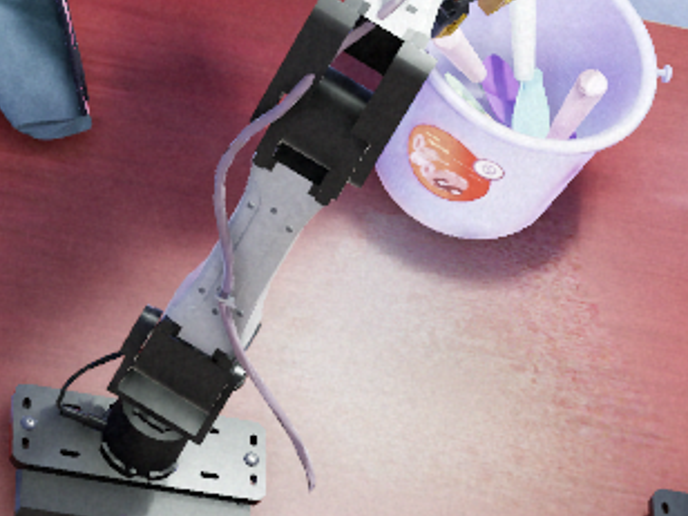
- Estimate the distance between the camera and the purple pink scoop at x=577, y=110. [metres] Round it. Digits only.
= 2.9
- Measure how far pixel x=54, y=128 and the purple pink scoop at x=577, y=110 are from each other. [metres] Round it. Digits only.
= 0.4
- Does pixel x=211, y=284 sit beyond the 1 metre mark from the camera? (Y/N)
= Y.
- Distance of pixel x=63, y=70 from the lens (metres)? Round it. Digits only.
= 2.9
- How far away from the viewer does pixel x=186, y=467 sit (metres)? Round it. Digits only.
= 2.8
